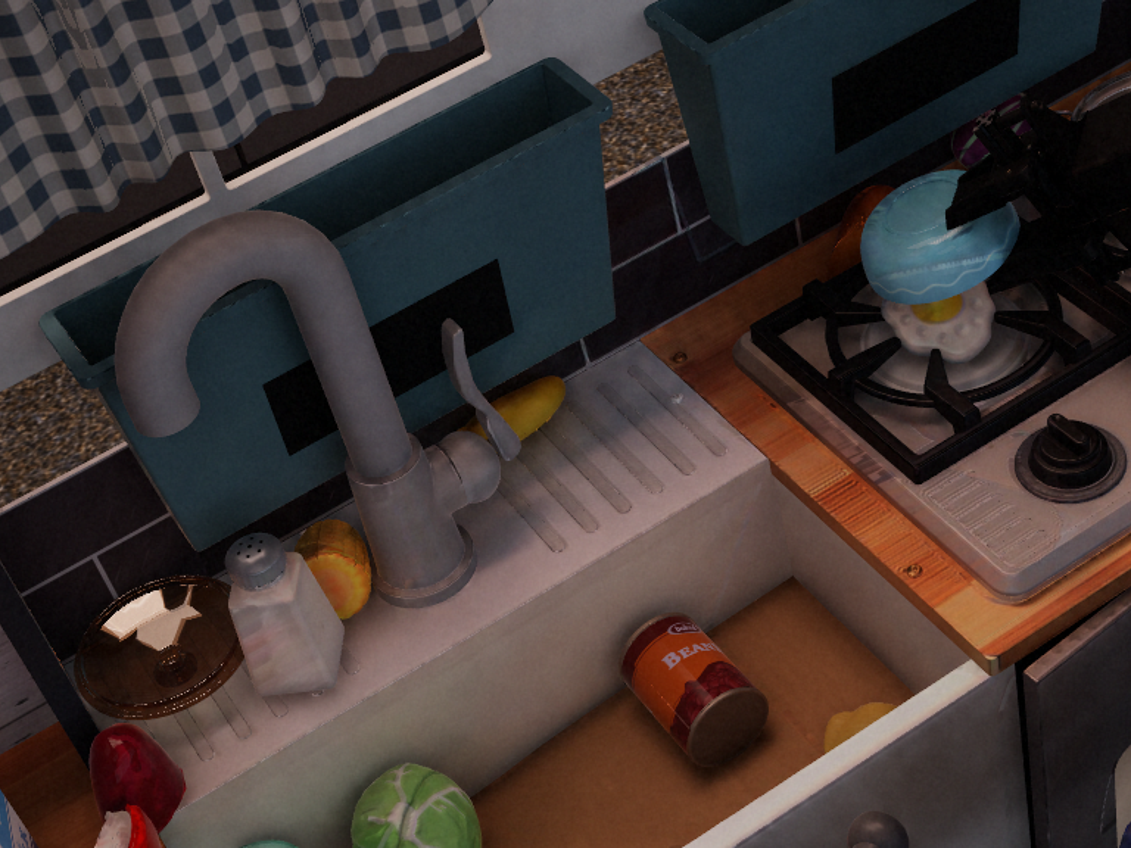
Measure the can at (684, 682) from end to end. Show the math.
Real size ≈ 7.4 cm
Edges: (636, 631), (747, 748)
Size in pixels = √((747 − 636)² + (748 − 631)²) = 161 px
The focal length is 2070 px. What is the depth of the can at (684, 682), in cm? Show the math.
Distance from the camera = focal length × real size / size in pixels = 2070 × 7.4 / 161 = 95.1 cm
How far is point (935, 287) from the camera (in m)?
0.929
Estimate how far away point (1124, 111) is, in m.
0.890
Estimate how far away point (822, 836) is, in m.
0.862
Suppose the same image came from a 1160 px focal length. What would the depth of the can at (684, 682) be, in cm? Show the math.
Distance from the camera = focal length × real size / size in pixels = 1160 × 7.4 / 161 = 53.3 cm
